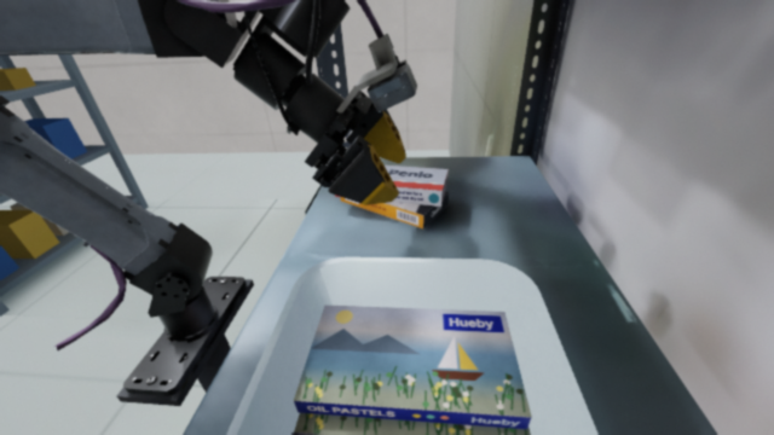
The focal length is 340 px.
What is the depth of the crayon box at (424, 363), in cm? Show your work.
Actual span ~ 15.5 cm
Edges: (308, 355), (519, 371)
Apparent span = sqrt((519 - 308)**2 + (371 - 355)**2) = 212 px
Depth = focal length * actual span / apparent span = 340 * 15.5 / 212 = 24.9 cm
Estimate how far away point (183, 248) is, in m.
0.414
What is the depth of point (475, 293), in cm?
30.3
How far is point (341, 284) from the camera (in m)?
0.312
